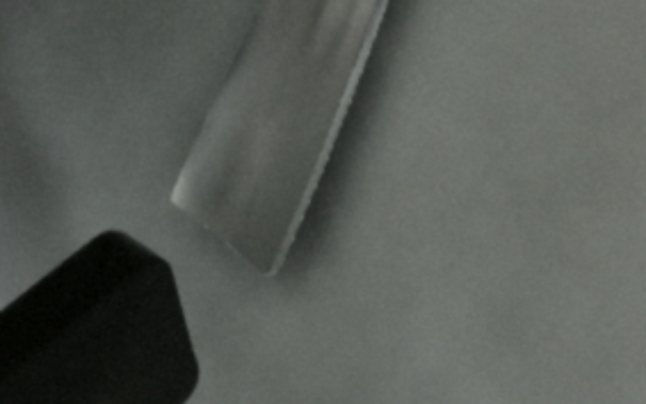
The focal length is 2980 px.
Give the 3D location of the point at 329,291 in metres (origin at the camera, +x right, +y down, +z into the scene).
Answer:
(0.001, 0.011, 0.361)

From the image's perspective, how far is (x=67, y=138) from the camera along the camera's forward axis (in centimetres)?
39.0

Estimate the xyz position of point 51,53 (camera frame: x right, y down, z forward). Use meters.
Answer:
(-0.036, -0.019, 0.391)

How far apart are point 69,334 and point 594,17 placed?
3.06 inches

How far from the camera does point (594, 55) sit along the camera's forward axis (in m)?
0.33

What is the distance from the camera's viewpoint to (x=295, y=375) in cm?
36.5

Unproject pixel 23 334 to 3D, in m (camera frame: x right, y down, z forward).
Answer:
(-0.029, 0.013, 0.288)

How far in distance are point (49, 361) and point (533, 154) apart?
0.07m

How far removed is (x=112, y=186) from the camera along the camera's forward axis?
1.263 ft

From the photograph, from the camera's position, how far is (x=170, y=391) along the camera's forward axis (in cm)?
30.4

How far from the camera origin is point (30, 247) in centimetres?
39.6

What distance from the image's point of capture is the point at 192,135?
375 millimetres

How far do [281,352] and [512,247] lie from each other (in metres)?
0.04

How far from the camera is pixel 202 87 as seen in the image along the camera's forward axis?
37.4cm

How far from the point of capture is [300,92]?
357 millimetres

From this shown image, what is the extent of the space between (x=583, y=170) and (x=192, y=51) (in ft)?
0.20

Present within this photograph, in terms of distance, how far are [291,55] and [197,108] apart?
0.02 m

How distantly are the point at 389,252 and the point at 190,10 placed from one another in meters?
0.04
